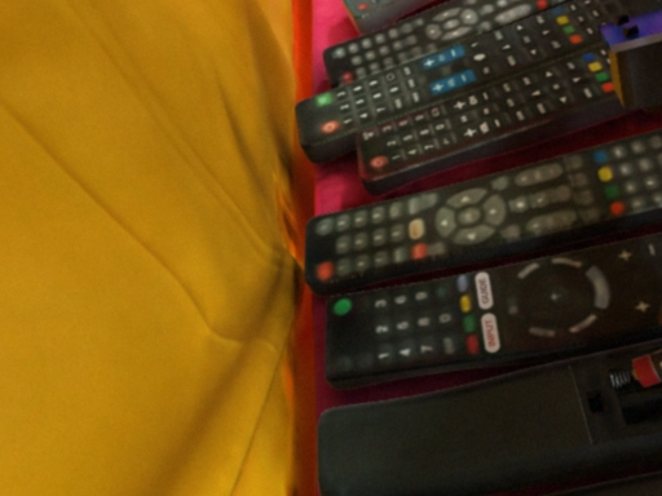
am i right that the surface at (9, 158) is further from camera than the black remote @ (440, 75)
(Y/N)
Answer: N.
depth from camera for the surface at (75, 483)
Give it in centimeters.
Answer: 17 cm.
So how far away from us is the surface at (211, 349) in this picture (centimeters)?
Answer: 25 cm.
What's the camera's distance to the surface at (25, 145) (centimeters)?
Answer: 19 cm.
How far back from the surface at (171, 423) is the surface at (397, 34) along the optical axis (centimeters)?
Answer: 21 cm.
How far off is the surface at (548, 105) from whoever took this picture (centimeters)?
Answer: 33 cm.
